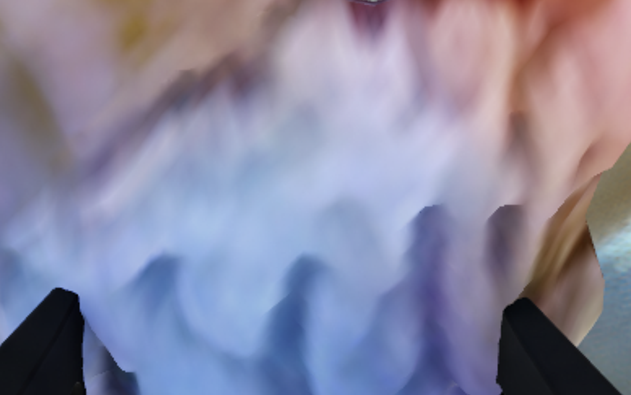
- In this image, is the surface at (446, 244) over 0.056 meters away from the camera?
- yep
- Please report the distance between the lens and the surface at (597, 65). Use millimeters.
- 84 millimeters
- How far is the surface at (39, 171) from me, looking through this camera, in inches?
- 3.6 inches
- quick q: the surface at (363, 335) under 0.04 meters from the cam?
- nope
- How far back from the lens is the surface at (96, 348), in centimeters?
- 9.0 centimeters
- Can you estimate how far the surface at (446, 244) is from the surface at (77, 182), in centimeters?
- 4.7 centimeters
